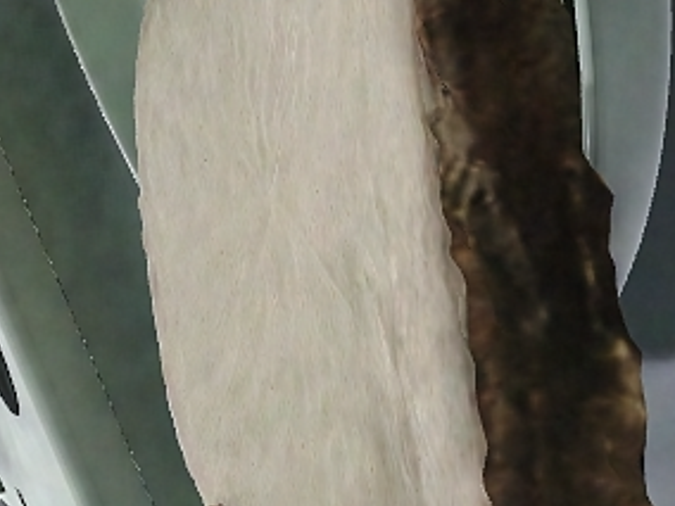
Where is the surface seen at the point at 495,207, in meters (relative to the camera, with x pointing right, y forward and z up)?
(0.015, 0.113, 0.004)

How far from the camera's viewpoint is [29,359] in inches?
10.47

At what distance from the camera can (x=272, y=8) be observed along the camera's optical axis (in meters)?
0.16

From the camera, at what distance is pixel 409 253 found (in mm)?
123

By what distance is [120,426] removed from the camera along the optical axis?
0.27 m

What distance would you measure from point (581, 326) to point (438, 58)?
0.093 ft

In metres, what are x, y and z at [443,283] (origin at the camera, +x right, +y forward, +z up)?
(0.010, 0.115, -0.003)

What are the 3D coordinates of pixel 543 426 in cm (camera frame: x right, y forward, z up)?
(1.9, 11.2, -1.6)

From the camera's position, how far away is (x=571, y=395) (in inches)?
4.39

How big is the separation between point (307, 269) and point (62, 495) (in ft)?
0.49

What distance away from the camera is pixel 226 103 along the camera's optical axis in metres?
0.18

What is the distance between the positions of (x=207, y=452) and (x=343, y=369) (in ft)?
0.20

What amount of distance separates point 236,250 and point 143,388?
100 millimetres

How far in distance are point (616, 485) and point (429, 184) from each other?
33 mm

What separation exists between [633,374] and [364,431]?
0.04m

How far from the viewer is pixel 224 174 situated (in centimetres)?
18.4

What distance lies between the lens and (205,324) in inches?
7.87

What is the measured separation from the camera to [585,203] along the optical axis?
11.5cm
